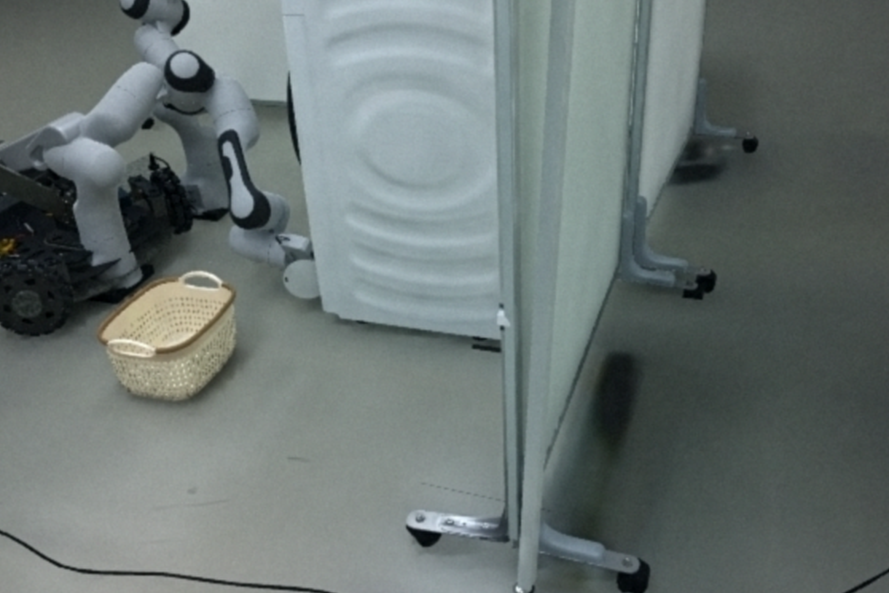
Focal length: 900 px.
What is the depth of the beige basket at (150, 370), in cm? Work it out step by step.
True size ~ 32.4 cm
Opposite edges: (122, 385), (226, 282)
Size in pixels = sqrt((226 - 122)**2 + (385 - 282)**2) = 146 px
Depth = focal length * true size / size in pixels = 900 * 32.4 / 146 = 199.7 cm
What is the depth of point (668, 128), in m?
2.46
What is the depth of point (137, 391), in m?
1.95
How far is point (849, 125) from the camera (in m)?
3.07
